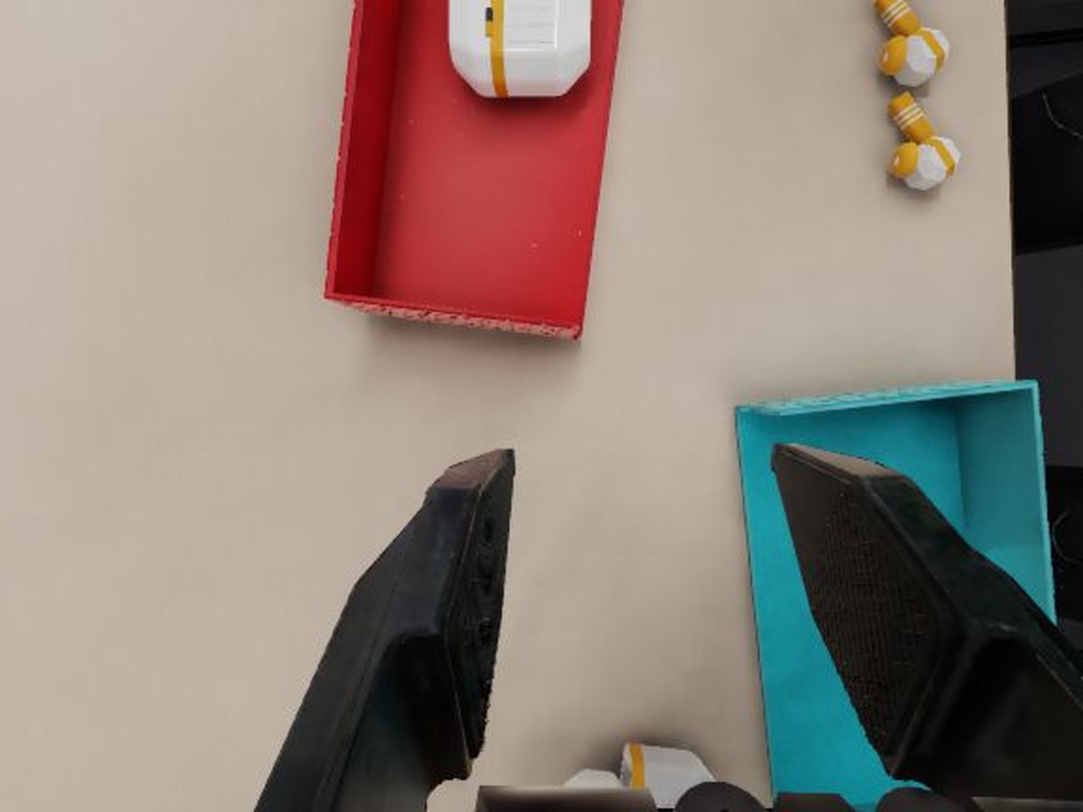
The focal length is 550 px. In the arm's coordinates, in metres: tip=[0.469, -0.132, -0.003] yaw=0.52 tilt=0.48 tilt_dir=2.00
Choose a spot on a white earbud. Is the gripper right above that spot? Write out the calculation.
White earbud: at (918, 57)
Where the gripper would land: (606, 420)
Error right in the image ≈ 0.097 m
Error up in the image ≈ 0.113 m
Image right, in the arm's axes = (cos(yaw), sin(yaw)) = (cos(0.52), sin(0.52)) = (0.868, 0.497)
Image up, in the arm's axes = (-sin(yaw), cos(yaw)) = (-0.497, 0.868)
Move = error right × image right + error up × image up = 0.097 × (0.868, 0.497) + 0.113 × (-0.497, 0.868) = (0.028, 0.146) m
Goal = tip + move = (0.469, -0.132) + (0.028, 0.146) = (0.497, 0.014) m
Length of the move = √(0.028² + 0.146²) = 0.149 m
Lined up (within 0.02 m)? 0.149 ≥ 0.02, so no
